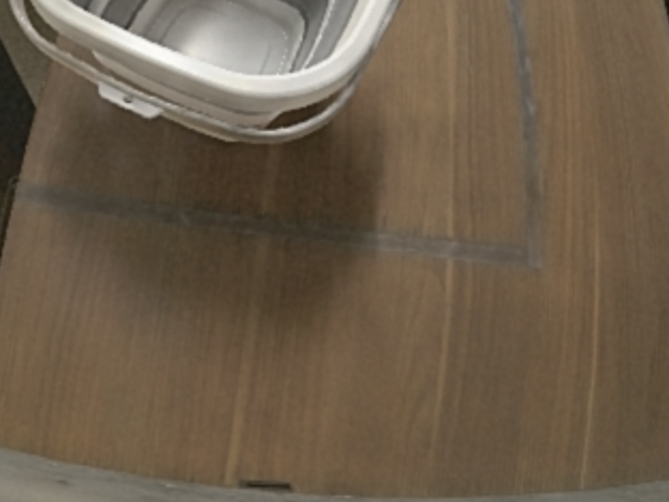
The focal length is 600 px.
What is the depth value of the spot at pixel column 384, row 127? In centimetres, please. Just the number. 55.8
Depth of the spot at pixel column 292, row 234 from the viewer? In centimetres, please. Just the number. 51.7
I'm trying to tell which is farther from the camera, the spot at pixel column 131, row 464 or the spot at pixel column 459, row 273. spot at pixel column 459, row 273
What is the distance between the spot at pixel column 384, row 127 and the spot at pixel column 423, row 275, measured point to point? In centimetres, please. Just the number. 14.2
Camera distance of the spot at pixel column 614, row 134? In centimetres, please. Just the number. 63.0
